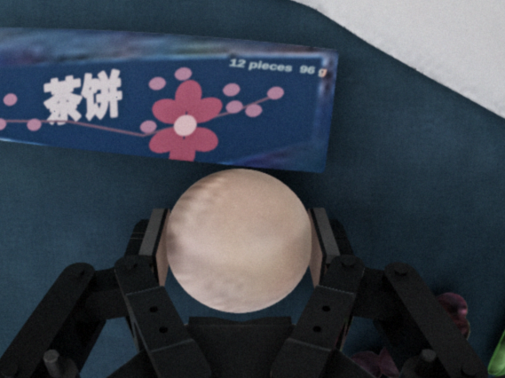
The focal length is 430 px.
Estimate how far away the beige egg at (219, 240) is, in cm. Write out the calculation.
Real span ≈ 5.9 cm
Endpoints: (165, 240), (311, 240)
Apparent span = 311 - 165 = 146 px
Distance = focal length · real span / apparent span = 430 · 5.9 / 146 = 17.4 cm
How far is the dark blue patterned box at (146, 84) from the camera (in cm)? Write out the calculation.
Real span ≈ 4.8 cm
Endpoints: (140, 156), (151, 32)
Apparent span = √((151 - 140)² + (156 - 32)²) = 124 px
Distance = focal length · real span / apparent span = 430 · 4.8 / 124 = 16.6 cm
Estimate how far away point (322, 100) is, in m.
0.16
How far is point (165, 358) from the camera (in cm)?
9.7
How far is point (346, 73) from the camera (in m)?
0.20
